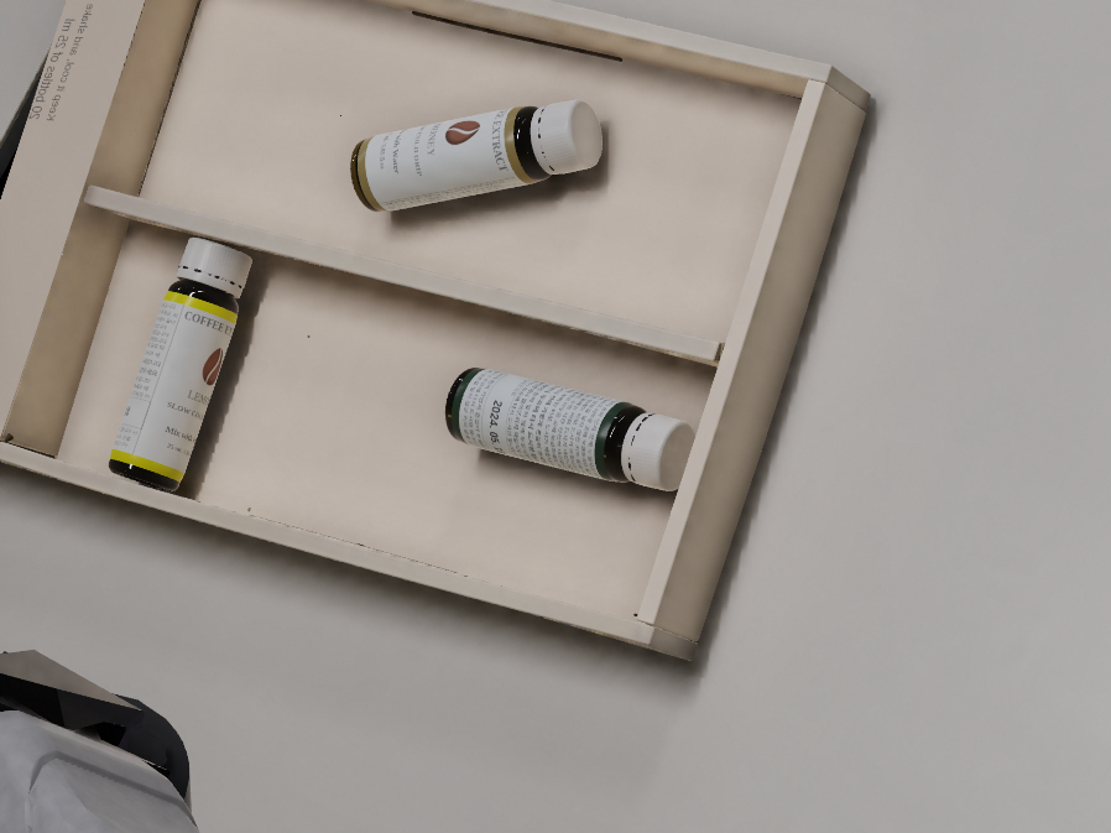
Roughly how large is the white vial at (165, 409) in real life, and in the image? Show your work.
True span ≈ 6.5 cm
Opposite edges: (140, 482), (208, 286)
Span in the image = sqrt((208 - 140)^2 + (482 - 286)^2) = 207 px
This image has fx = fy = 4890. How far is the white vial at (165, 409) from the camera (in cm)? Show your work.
Distance = focal length * true span / span in the image = 4890 * 6.5 / 207 = 153.6 cm
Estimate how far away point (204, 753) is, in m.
1.52
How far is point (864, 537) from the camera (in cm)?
143.1
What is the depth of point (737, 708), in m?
1.44
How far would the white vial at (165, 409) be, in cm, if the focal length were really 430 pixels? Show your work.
Distance = focal length * true span / span in the image = 430 * 6.5 / 207 = 13.5 cm
